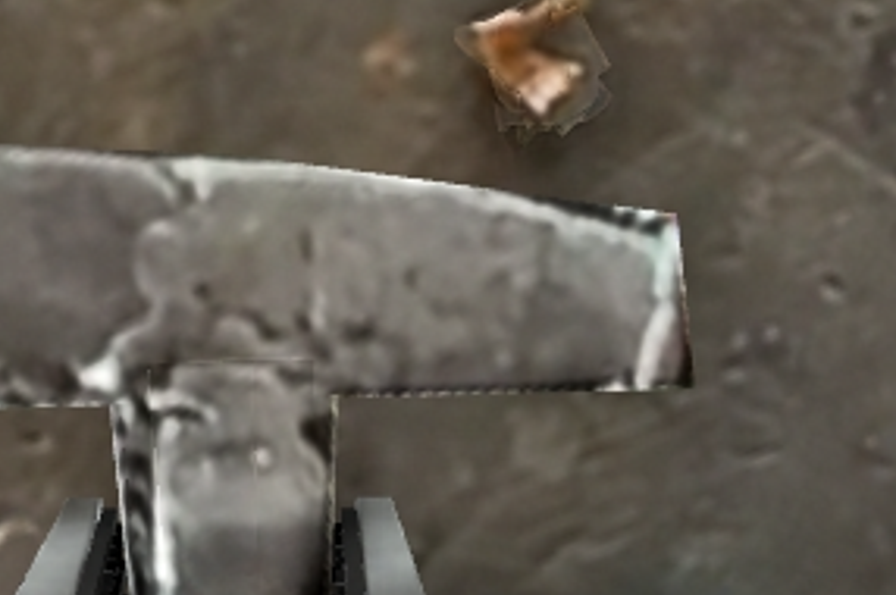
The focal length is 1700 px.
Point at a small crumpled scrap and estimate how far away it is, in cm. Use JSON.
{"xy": [531, 76], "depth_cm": 23.9}
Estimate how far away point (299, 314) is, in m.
0.199
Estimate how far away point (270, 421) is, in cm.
19.6
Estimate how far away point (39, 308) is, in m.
0.197
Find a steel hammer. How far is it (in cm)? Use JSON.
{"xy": [220, 396], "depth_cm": 19.4}
